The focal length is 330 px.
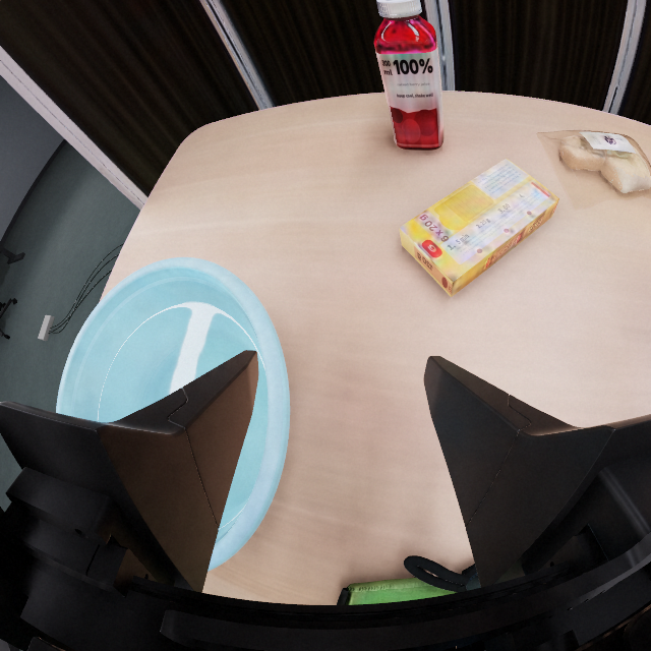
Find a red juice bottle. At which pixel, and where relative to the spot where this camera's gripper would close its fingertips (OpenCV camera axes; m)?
(422, 119), offset (0.099, -0.236, 0.183)

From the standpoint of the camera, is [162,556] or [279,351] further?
[279,351]

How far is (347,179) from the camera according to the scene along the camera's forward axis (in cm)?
35.4

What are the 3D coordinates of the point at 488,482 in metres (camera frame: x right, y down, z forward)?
(0.039, 0.038, 0.066)

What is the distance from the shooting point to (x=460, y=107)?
0.355 meters

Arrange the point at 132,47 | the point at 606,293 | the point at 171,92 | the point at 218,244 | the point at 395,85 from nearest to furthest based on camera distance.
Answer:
the point at 606,293, the point at 395,85, the point at 218,244, the point at 132,47, the point at 171,92

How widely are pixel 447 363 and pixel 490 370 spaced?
0.171m

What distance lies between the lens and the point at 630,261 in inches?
8.76

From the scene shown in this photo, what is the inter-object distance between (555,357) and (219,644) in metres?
0.286

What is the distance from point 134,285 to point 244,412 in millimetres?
241

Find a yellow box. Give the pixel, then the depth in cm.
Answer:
[461, 227], 25.8 cm

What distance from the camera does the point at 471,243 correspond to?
0.821 feet

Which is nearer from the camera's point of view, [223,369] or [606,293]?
[223,369]

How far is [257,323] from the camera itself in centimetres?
20.2

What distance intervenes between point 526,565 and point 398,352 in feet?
0.721

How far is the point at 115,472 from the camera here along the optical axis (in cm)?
3.5

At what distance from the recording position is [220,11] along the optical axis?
50.2 cm

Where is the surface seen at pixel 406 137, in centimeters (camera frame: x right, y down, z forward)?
(9.3, -21.5, 32.4)

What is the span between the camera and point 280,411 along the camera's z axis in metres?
0.177
